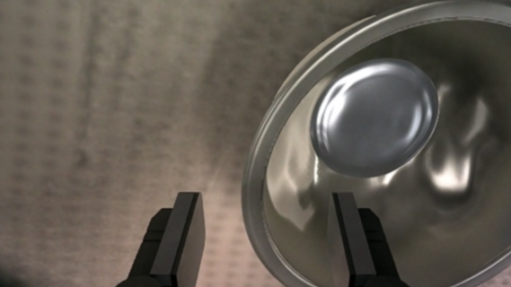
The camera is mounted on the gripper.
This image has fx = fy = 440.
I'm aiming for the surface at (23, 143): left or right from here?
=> left
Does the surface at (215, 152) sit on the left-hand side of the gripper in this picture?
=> yes
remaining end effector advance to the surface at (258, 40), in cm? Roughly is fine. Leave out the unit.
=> 7
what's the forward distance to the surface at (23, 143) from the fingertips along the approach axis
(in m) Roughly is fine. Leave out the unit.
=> 0.05
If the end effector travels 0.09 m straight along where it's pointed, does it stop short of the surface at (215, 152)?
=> no
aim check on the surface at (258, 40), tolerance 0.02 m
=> no
